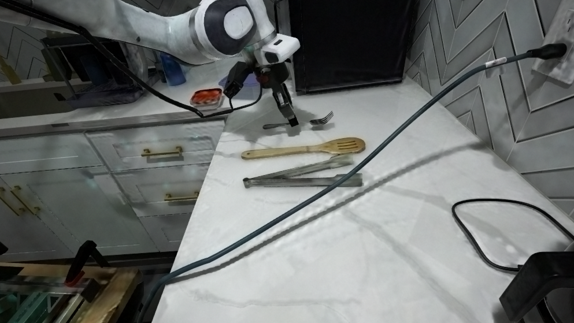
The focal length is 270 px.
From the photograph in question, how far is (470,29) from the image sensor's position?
612mm

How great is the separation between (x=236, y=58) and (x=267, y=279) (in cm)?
127.4

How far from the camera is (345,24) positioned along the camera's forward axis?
789mm

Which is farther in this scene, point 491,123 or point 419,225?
point 491,123

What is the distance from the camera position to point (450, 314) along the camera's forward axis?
0.33 meters

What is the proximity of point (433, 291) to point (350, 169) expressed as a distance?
27.8cm

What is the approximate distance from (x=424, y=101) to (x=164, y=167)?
3.199 feet

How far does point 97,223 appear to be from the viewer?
50.55 inches

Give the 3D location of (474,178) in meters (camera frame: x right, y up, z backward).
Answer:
(0.364, -0.033, -0.514)

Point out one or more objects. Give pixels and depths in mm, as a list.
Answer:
- drawer [155,149]: 1035 mm
- dish rack [82,97]: 1085 mm
- cabinet door [62,202]: 1200 mm

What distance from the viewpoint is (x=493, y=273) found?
1.190 ft

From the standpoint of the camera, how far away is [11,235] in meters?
1.33

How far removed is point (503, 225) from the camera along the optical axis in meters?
0.42

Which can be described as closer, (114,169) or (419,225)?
(419,225)

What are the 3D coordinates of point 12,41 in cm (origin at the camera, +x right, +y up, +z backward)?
(-141.5, 61.9, -137.7)

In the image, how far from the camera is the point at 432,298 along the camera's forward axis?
34.5 cm

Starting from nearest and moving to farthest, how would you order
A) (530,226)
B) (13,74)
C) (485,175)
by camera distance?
(530,226)
(485,175)
(13,74)

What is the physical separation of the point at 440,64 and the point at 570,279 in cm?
68.0
